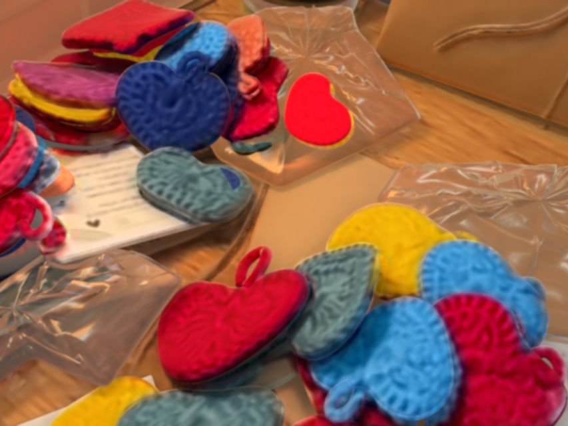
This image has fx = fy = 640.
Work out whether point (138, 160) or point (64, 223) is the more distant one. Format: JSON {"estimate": "point (138, 160)"}
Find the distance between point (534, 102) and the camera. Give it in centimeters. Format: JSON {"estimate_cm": 31}
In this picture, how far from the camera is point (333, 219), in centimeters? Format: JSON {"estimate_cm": 26}
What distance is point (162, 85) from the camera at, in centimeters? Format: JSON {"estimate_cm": 27}
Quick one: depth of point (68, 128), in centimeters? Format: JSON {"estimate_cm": 26}
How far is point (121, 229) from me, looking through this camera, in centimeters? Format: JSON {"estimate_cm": 24}
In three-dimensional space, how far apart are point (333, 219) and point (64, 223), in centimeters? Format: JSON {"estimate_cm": 10}
